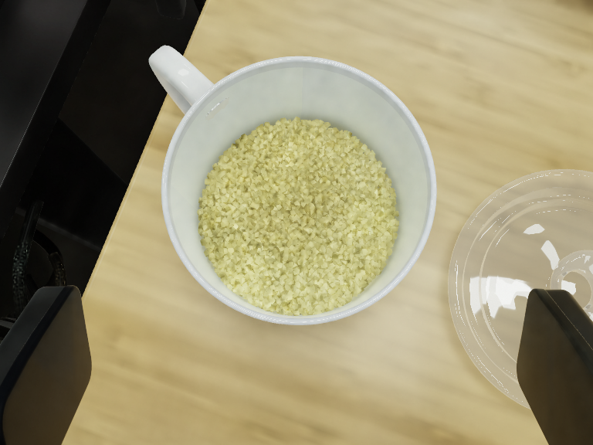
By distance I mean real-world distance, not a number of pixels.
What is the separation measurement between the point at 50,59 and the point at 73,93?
75.4 centimetres

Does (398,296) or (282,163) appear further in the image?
(398,296)

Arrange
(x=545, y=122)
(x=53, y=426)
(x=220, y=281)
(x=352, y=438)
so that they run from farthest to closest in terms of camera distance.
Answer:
(x=545, y=122)
(x=352, y=438)
(x=220, y=281)
(x=53, y=426)

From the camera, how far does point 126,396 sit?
9.22 inches

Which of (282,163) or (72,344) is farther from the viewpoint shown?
(282,163)

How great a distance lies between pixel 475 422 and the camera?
0.764 feet

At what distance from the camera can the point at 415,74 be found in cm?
25.7

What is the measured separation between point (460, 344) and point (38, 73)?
0.837 feet

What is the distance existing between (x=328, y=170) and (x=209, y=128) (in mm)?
43

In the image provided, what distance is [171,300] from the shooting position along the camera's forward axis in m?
0.24

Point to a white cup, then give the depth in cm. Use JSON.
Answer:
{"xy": [329, 86], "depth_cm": 18.3}

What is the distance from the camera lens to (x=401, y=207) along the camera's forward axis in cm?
19.9

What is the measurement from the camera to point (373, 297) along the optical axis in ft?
0.52

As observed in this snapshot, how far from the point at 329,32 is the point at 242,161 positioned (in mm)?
85

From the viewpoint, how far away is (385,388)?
235 millimetres

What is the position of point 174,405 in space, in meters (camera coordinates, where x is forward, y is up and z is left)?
(0.234, -0.068, 0.045)

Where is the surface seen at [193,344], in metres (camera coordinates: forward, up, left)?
(0.238, -0.046, 0.039)

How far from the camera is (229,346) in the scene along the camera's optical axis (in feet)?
0.78
